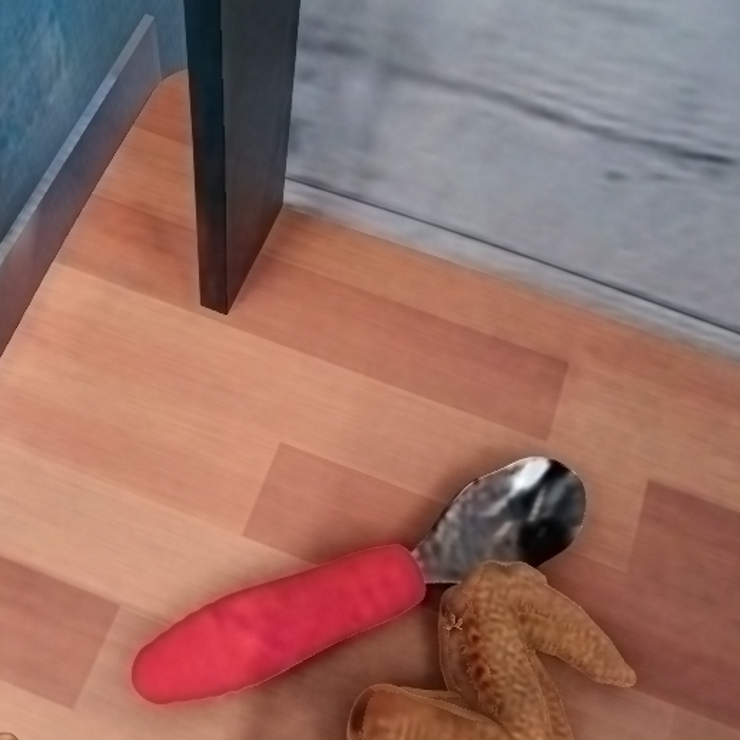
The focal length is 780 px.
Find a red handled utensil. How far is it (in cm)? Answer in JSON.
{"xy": [510, 530], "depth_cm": 21.9}
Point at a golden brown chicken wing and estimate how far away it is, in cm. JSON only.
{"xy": [434, 734], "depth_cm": 17.7}
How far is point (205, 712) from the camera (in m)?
0.201
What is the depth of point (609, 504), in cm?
22.5
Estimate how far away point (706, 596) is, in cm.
21.7
